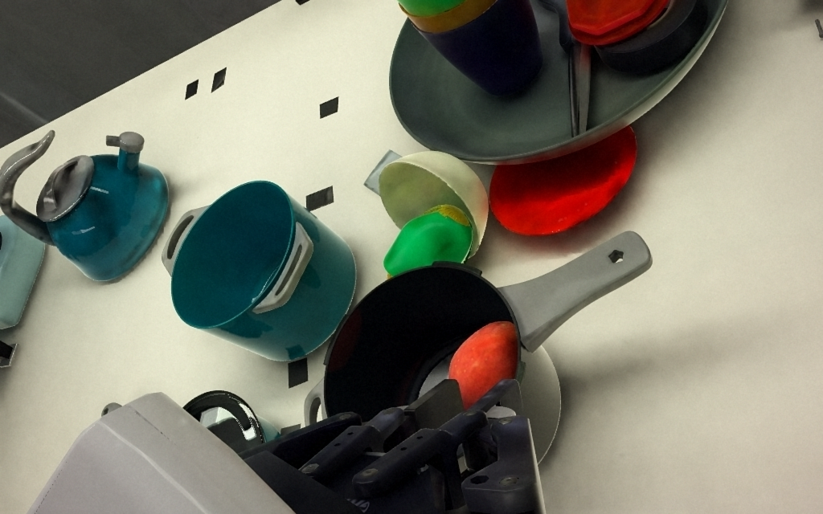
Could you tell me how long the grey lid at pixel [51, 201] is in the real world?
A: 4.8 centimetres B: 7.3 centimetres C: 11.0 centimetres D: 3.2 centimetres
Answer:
B
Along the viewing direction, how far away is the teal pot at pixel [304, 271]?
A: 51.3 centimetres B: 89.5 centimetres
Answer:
A
